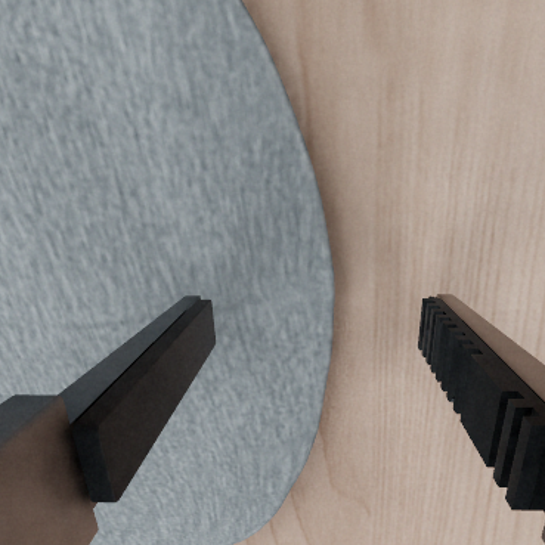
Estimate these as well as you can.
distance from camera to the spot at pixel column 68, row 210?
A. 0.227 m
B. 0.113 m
B
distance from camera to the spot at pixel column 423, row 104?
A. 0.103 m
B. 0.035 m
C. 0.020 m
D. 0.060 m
A
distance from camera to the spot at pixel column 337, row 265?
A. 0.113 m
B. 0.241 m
A
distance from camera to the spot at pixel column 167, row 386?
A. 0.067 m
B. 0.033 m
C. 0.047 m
A
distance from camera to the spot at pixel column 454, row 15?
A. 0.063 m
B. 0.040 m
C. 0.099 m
C
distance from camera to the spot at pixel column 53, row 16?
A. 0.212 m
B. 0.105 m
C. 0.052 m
B
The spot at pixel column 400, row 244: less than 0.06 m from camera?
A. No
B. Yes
A
